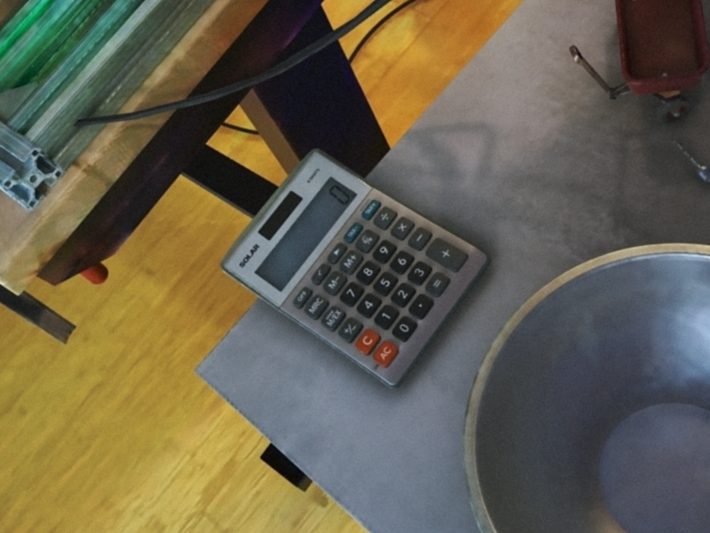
(1) Tell me: the calculator at (x=307, y=239) or the surface at (x=254, y=104), which is nearer the camera?
Solution: Closer: the calculator at (x=307, y=239)
(2) So how far away from us is the red open container at (x=658, y=25) in this picture?
Solution: Looks like 0.581m.
(3) Could you check which is nearer to the camera, the surface at (x=642, y=497) or the surface at (x=569, y=187)?
Solution: The surface at (x=642, y=497) is closer.
(4) How far is the surface at (x=692, y=388) from where the picture was taken?
Solution: I'd say 0.500m.
(5) What's the camera's distance to the surface at (x=546, y=80)?
Solution: Looks like 0.620m.
(6) Checking: how far is the surface at (x=299, y=169) from my camera right now?
Solution: It's about 0.615m away.
(7) How far off is the surface at (x=521, y=255) from whoever took this picture?
Solution: The surface at (x=521, y=255) sits about 0.570m away.
